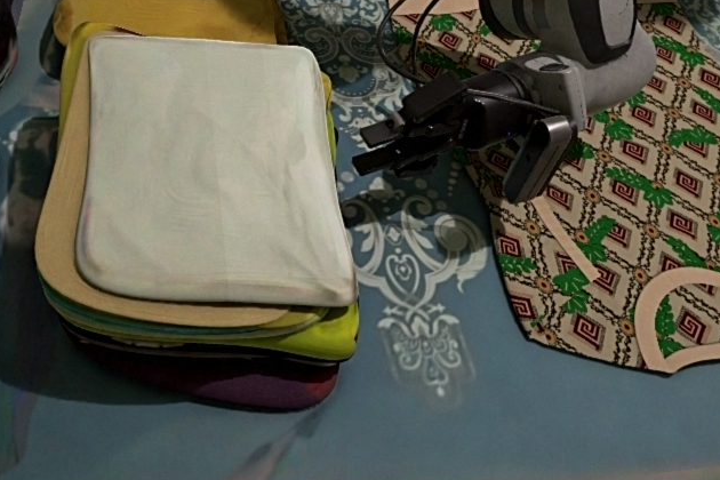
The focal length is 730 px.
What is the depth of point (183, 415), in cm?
65.9
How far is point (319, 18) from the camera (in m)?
1.011
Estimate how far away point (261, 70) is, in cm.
74.9
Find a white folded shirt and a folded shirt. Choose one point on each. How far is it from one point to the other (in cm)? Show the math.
White folded shirt: at (158, 222), depth ≈ 62.9 cm
Folded shirt: at (253, 335), depth ≈ 62.1 cm
Difference in the image plane ≈ 12.7 cm
Depth difference = 62.9 − 62.1 = 0.8 cm
Distance = √(difference in the image plane² + depth difference²) = √(12.7² + 0.8²) = 12.7 cm
